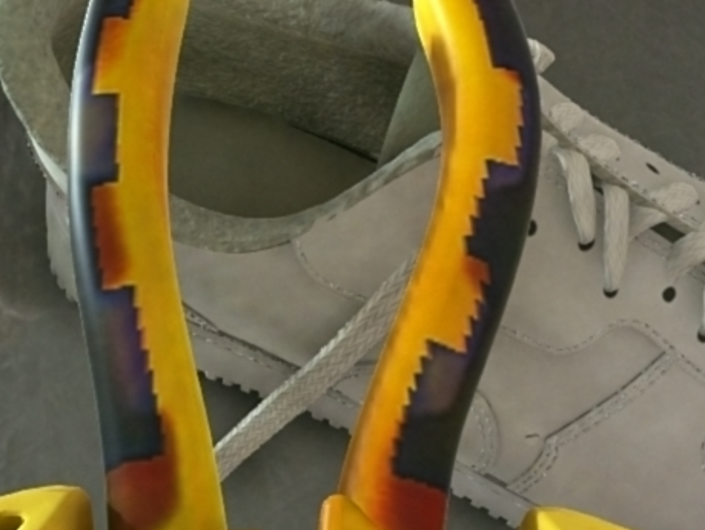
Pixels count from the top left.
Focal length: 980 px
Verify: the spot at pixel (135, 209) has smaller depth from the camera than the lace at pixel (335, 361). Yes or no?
Yes

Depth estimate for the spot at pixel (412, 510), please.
0.088 m

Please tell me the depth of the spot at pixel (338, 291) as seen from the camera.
0.204 m

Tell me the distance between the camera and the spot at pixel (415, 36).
0.206 m

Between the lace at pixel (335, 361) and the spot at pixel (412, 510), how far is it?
0.125 m

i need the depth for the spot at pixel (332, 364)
0.214 m

